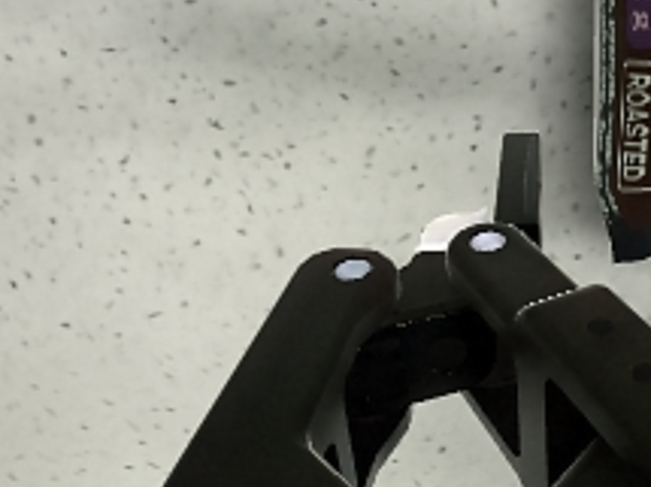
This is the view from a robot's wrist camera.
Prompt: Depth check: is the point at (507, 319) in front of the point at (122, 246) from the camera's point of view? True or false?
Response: True.

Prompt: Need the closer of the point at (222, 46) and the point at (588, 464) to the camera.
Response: The point at (588, 464).

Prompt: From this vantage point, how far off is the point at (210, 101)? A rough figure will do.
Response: ~26 cm.

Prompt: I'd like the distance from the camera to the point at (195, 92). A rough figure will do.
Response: ~26 cm.

